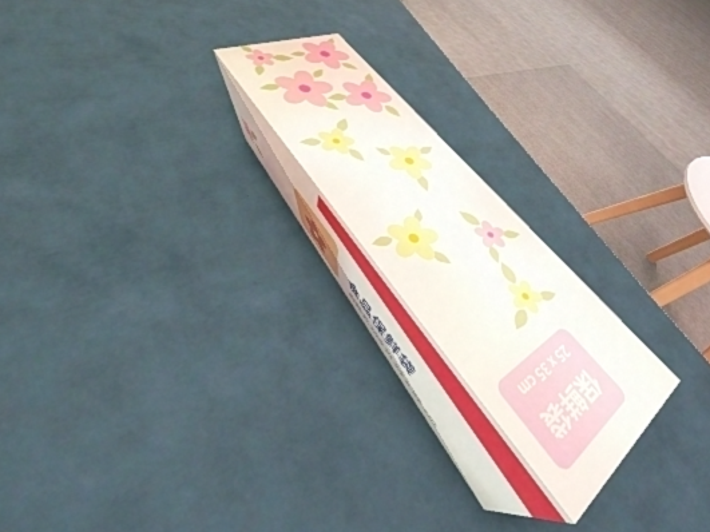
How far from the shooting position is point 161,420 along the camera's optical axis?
124mm

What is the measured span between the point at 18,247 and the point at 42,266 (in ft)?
0.037

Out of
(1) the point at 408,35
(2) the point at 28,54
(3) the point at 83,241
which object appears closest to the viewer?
(3) the point at 83,241

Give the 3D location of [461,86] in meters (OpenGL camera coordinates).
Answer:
(0.076, 0.127, -0.247)

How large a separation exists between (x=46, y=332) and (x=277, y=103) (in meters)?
0.107

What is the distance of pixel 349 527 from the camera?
0.122 meters

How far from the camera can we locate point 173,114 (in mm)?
179

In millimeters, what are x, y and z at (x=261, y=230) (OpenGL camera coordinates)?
(-39, 16, -161)

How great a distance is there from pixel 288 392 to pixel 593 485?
9.4cm

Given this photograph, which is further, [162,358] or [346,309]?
[346,309]

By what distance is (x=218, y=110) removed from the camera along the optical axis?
187 millimetres

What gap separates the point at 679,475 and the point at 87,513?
0.210m

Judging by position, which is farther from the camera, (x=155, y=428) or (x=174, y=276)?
(x=174, y=276)

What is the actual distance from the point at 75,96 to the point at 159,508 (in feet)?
0.563

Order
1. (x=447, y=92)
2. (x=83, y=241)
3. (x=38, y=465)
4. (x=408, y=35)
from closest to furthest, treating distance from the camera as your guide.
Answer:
1. (x=38, y=465)
2. (x=83, y=241)
3. (x=447, y=92)
4. (x=408, y=35)

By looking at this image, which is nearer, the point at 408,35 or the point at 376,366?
the point at 376,366

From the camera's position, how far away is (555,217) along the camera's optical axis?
207mm

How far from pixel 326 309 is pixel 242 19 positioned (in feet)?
0.644

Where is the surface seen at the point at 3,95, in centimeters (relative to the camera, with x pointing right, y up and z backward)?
(-15.0, 7.4, -16.4)

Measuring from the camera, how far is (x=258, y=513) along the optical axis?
4.69 inches

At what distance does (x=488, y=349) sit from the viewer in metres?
0.109

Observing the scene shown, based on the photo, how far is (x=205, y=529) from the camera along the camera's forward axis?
0.115 m

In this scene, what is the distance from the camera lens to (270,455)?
0.414ft
